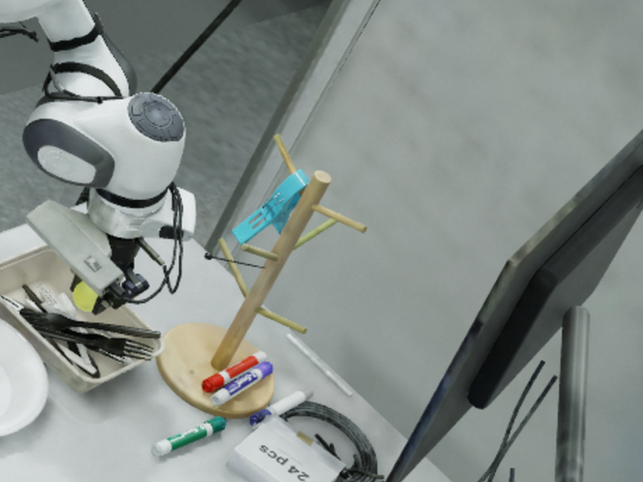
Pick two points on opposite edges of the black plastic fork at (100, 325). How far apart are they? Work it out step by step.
Real size ~ 15.0 cm
Endpoints: (39, 320), (159, 331)
Size in the image = sqrt((159 - 39)**2 + (331 - 320)**2) = 121 px
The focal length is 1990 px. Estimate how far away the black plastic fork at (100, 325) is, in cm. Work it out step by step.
Distance from the camera = focal length * real size / size in the image = 1990 * 15.0 / 121 = 246.7 cm
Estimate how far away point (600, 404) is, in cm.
318.4
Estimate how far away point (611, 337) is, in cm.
313.8
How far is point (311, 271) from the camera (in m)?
3.430
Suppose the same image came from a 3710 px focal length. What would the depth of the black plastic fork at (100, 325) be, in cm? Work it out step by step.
Distance from the camera = focal length * real size / size in the image = 3710 * 15.0 / 121 = 459.9 cm
